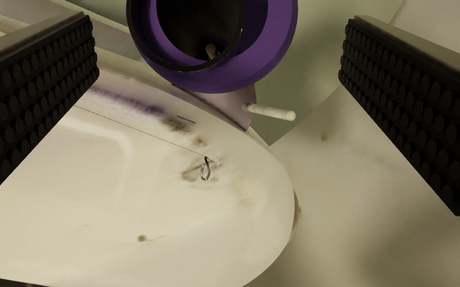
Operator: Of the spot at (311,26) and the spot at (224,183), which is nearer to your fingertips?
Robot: It's the spot at (224,183).
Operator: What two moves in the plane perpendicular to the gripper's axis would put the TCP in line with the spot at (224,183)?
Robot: In the end effector's frame, pointing the fingers straight at the spot at (224,183) calls for a shift of 0.1cm right and 9.9cm down.
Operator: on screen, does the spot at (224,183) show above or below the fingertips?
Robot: The spot at (224,183) appears below the fingertips in the image.
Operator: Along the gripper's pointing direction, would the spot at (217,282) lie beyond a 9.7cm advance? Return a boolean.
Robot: False
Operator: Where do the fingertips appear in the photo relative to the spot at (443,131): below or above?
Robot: The fingertips appear above the spot at (443,131) in the photo.
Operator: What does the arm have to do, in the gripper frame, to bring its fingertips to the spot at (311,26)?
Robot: The gripper should go 12.2cm right, 7.0cm down and 39.7cm forward.
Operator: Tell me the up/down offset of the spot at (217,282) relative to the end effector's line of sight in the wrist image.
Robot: About 17.2cm down.
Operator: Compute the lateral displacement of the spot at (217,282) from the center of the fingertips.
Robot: 0.4cm left, approximately.
